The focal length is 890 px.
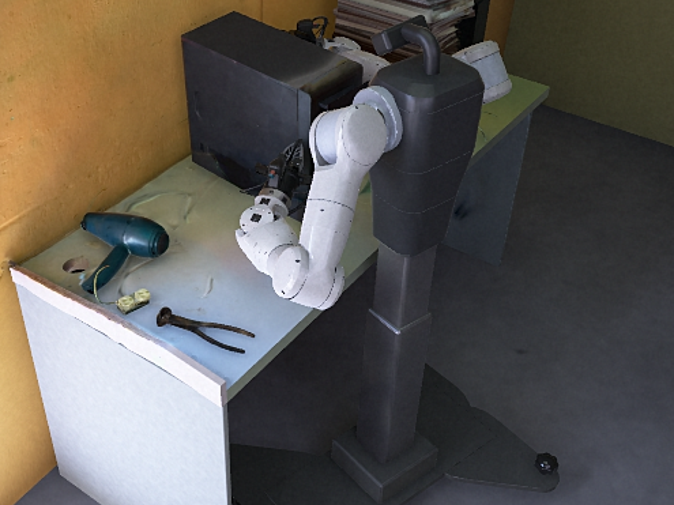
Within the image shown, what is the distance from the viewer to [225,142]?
89.91 inches

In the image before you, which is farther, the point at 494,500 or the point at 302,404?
the point at 302,404

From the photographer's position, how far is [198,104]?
7.504 ft

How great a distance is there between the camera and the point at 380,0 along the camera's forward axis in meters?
2.54

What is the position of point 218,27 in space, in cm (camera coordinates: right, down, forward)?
(-30.0, -56.9, 224.3)

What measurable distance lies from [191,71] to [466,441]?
4.266 feet

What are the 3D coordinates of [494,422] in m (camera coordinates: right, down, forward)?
(0.469, 0.506, 2.657)

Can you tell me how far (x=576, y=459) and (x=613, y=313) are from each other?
708 millimetres

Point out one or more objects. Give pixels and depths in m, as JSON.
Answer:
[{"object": "dark pliers", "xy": [165, 313], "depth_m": 1.941}, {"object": "dark teal hair dryer", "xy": [155, 244], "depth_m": 2.052}]

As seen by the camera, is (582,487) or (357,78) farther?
(582,487)

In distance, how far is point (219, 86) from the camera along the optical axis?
2.19m

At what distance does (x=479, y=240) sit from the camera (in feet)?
10.93

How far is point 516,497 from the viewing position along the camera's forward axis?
8.291ft

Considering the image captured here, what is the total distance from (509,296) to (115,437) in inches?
63.10

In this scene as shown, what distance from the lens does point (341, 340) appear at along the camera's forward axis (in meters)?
2.99

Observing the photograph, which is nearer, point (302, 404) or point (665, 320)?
point (302, 404)

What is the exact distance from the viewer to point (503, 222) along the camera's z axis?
3.23m

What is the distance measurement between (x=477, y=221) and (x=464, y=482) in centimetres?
111.2
